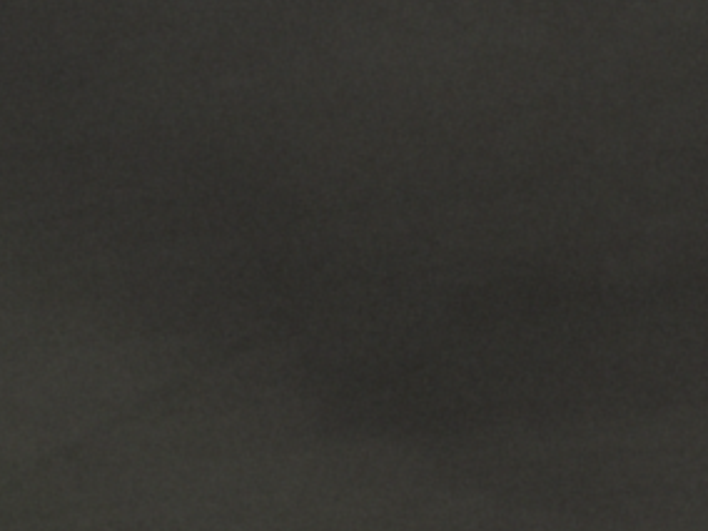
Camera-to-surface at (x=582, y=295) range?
23 centimetres

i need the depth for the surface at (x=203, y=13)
20 centimetres

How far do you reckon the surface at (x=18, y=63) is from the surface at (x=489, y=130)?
7 centimetres

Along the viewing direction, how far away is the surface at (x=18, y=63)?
21 centimetres

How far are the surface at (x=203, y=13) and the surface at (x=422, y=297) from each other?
6 centimetres

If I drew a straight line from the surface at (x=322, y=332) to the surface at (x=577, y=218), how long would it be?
5 centimetres

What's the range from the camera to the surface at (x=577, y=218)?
22 centimetres

